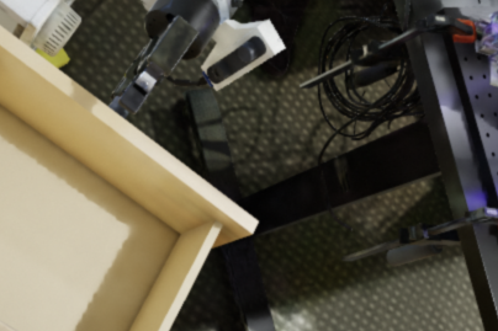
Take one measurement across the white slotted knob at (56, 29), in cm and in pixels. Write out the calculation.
Real size ~ 6.1 cm
Endpoints: (42, 50), (72, 8)
Size in pixels = sqrt((72 - 42)**2 + (50 - 8)**2) = 52 px
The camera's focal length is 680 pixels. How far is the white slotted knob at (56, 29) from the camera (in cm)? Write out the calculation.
Distance from the camera = focal length * real size / size in pixels = 680 * 6.1 / 52 = 79.8 cm
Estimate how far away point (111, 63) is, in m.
1.514
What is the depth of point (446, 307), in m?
1.815
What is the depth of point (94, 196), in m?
0.838
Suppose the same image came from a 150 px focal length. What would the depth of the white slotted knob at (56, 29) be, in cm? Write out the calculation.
Distance from the camera = focal length * real size / size in pixels = 150 * 6.1 / 52 = 17.6 cm
